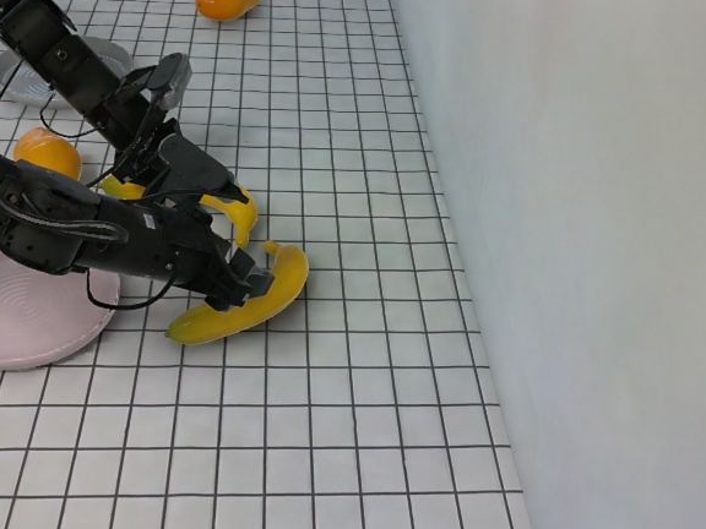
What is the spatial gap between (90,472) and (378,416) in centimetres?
24.9

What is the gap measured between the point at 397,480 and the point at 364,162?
18.98 inches

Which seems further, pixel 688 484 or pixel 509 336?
pixel 509 336

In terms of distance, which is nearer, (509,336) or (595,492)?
(595,492)

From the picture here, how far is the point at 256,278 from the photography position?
0.799 metres

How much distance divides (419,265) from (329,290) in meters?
0.109

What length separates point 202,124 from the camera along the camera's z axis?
115.6 cm

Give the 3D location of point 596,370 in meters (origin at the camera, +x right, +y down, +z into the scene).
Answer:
(0.160, 0.070, 0.589)

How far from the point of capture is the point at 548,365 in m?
0.686

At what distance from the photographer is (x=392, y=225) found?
1023 mm

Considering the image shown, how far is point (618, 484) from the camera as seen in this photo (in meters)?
0.552

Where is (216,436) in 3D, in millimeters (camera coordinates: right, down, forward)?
(-117, 148, 772)

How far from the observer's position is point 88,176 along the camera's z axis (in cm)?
105.2

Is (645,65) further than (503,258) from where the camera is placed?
No

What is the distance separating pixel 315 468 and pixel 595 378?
26.8cm

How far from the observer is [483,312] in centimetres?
88.5

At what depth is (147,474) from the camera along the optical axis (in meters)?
0.736

